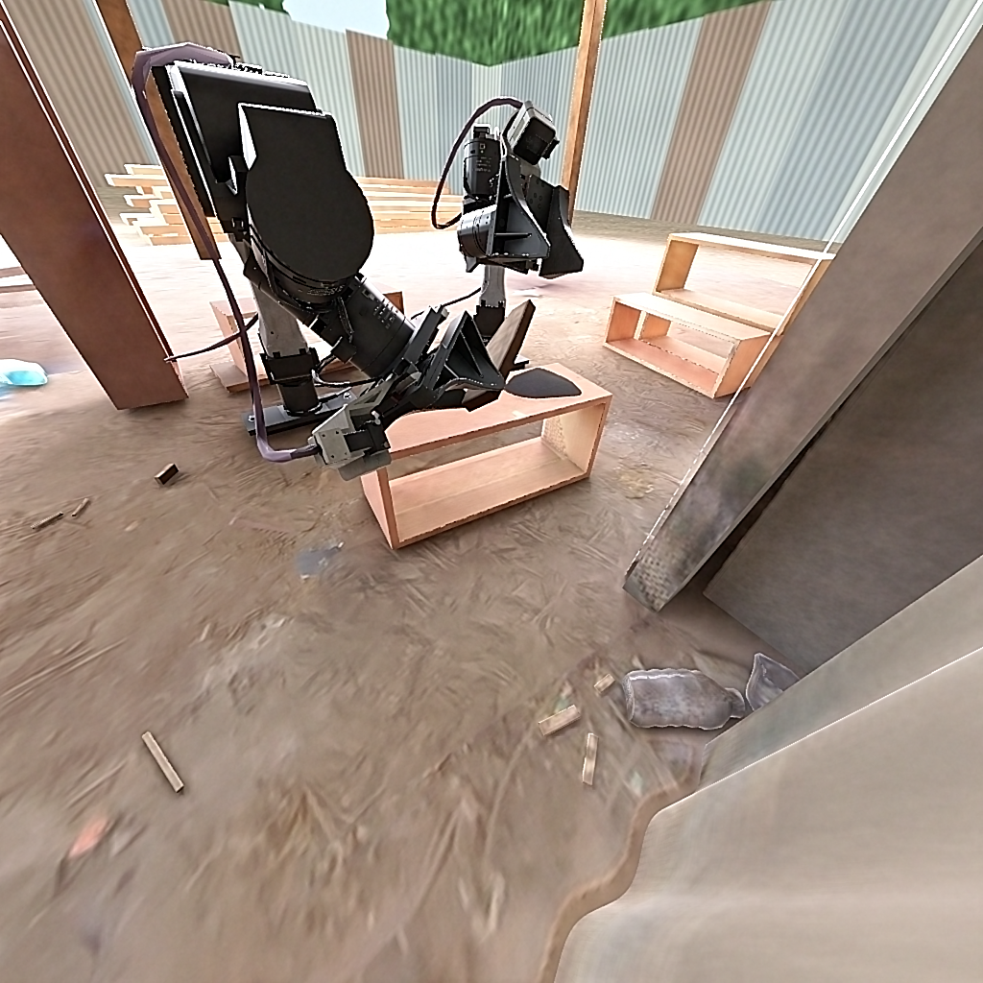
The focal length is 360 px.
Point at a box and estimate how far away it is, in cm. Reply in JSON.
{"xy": [621, 309], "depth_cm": 107.5}
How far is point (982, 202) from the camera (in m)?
0.165
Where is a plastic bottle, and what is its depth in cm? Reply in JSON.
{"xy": [686, 702], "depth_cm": 33.0}
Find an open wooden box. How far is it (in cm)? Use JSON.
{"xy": [492, 471], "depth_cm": 60.1}
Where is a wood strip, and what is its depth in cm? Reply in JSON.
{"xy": [504, 342], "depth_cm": 39.5}
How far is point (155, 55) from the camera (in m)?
0.193
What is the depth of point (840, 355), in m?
0.221
